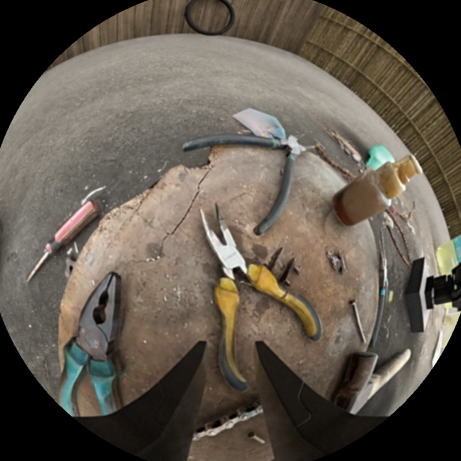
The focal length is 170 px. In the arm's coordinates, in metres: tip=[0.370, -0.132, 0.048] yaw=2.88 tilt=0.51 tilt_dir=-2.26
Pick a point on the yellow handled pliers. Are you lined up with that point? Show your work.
Yellow handled pliers: at (228, 289)
Where the gripper would land: (225, 341)
Error right in the image ≈ 0.002 m
Error up in the image ≈ 0.032 m
Image right, in the arm's axes = (cos(yaw), sin(yaw)) = (cos(2.88), sin(2.88)) = (-0.966, 0.259)
Image up, in the arm's axes = (-sin(yaw), cos(yaw)) = (-0.259, -0.966)
Move = error right × image right + error up × image up = 0.002 × (-0.966, 0.259) + 0.032 × (-0.259, -0.966) = (-0.010, -0.030) m
Target = tip + move = (0.370, -0.132) + (-0.010, -0.030) = (0.360, -0.162) m
Length of the move = √((-0.010)² + (-0.030)²) = 0.032 m
Lined up (within 0.02 m)? 0.032 ≥ 0.02, so no
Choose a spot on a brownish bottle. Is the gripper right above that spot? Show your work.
Brownish bottle: at (376, 184)
Where the gripper would land: (225, 341)
Error right in the image ≈ 0.117 m
Error up in the image ≈ 0.102 m
Image right, in the arm's axes = (cos(yaw), sin(yaw)) = (cos(2.88), sin(2.88)) = (-0.966, 0.259)
Image up, in the arm's axes = (-sin(yaw), cos(yaw)) = (-0.259, -0.966)
Move = error right × image right + error up × image up = 0.117 × (-0.966, 0.259) + 0.102 × (-0.259, -0.966) = (-0.139, -0.068) m
Target = tip + move = (0.370, -0.132) + (-0.139, -0.068) = (0.231, -0.200) m
Length of the move = √((-0.139)² + (-0.068)²) = 0.155 m
Lined up (within 0.02 m)? 0.155 ≥ 0.02, so no
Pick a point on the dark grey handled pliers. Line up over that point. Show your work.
Dark grey handled pliers: at (284, 194)
Where the gripper would land: (225, 341)
Error right in the image ≈ 0.046 m
Error up in the image ≈ 0.101 m
Image right, in the arm's axes = (cos(yaw), sin(yaw)) = (cos(2.88), sin(2.88)) = (-0.966, 0.259)
Image up, in the arm's axes = (-sin(yaw), cos(yaw)) = (-0.259, -0.966)
Move = error right × image right + error up × image up = 0.046 × (-0.966, 0.259) + 0.101 × (-0.259, -0.966) = (-0.071, -0.086) m
Target = tip + move = (0.370, -0.132) + (-0.071, -0.086) = (0.299, -0.218) m
Length of the move = √((-0.071)² + (-0.086)²) = 0.112 m
Already lined up (within 0.02 m)? 0.112 ≥ 0.02, so no
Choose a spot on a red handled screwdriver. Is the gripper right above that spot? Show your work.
Red handled screwdriver: at (87, 209)
Where the gripper would land: (225, 341)
Error right in the image ≈ -0.132 m
Error up in the image ≈ 0.093 m
Image right, in the arm's axes = (cos(yaw), sin(yaw)) = (cos(2.88), sin(2.88)) = (-0.966, 0.259)
Image up, in the arm's axes = (-sin(yaw), cos(yaw)) = (-0.259, -0.966)
Move = error right × image right + error up × image up = -0.132 × (-0.966, 0.259) + 0.093 × (-0.259, -0.966) = (0.103, -0.124) m
Target = tip + move = (0.370, -0.132) + (0.103, -0.124) = (0.473, -0.256) m
Length of the move = √(0.103² + (-0.124)²) = 0.161 m
Lined up (within 0.02 m)? 0.161 ≥ 0.02, so no
